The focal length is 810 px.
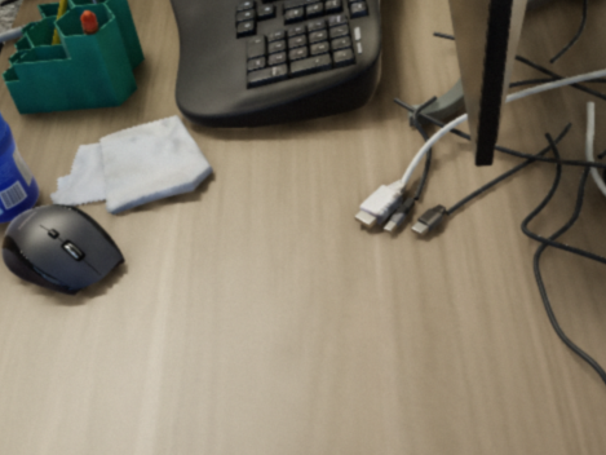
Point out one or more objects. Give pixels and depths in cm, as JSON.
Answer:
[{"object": "white cable", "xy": [379, 204], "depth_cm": 65.9}, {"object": "black cables", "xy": [595, 366], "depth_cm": 53.8}, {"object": "green pen holder", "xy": [111, 52], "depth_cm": 76.9}, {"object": "black mouse", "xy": [61, 252], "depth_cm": 63.3}, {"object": "gray cloth", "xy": [122, 159], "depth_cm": 73.3}]

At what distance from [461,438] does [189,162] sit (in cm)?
33.9

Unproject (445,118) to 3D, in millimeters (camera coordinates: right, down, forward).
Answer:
(129, -99, 743)

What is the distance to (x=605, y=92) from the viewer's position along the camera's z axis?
74.4 centimetres

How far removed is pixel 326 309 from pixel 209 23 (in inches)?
14.66

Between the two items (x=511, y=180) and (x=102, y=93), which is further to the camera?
(x=102, y=93)

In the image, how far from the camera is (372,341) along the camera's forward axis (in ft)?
1.926

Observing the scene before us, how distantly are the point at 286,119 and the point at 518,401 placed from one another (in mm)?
335

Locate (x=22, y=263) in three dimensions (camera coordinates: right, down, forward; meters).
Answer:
(-0.222, 0.028, 0.636)

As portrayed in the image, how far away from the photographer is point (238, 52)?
30.96 inches

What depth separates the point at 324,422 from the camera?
548 mm

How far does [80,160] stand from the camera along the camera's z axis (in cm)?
74.6

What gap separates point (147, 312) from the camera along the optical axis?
0.625m

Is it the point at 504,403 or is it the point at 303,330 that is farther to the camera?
the point at 303,330

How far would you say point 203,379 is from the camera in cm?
57.9

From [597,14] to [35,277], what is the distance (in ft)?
1.958

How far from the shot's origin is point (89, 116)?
0.798m
